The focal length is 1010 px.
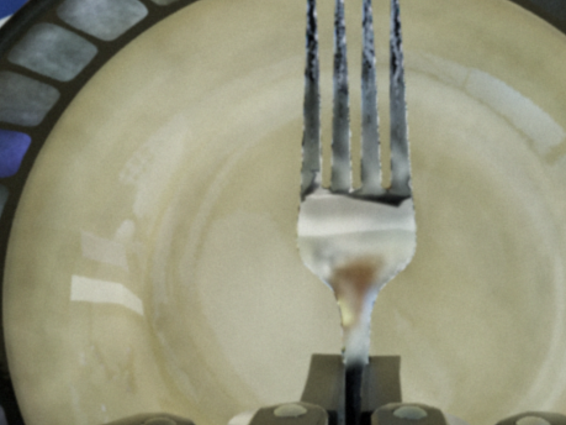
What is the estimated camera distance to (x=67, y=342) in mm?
261

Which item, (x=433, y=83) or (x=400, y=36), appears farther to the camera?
(x=433, y=83)

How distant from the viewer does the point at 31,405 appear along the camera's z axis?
10.00 inches

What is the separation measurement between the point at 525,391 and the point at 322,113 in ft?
0.298

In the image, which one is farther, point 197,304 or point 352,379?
point 197,304

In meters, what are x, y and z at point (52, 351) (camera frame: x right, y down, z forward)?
(-0.057, 0.034, 0.259)

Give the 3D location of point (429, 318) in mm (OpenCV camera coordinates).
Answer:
(39, 28, 265)

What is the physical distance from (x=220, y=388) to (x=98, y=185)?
0.066 m

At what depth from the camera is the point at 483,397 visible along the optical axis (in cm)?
26.7

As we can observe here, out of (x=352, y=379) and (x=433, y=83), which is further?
(x=433, y=83)

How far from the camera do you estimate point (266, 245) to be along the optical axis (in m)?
0.267

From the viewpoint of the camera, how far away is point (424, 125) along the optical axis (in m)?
0.253

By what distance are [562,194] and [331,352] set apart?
74mm

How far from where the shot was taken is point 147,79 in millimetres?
240

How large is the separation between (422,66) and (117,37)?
0.238 ft

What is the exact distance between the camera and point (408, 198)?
19.8 centimetres

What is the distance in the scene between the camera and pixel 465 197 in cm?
25.7
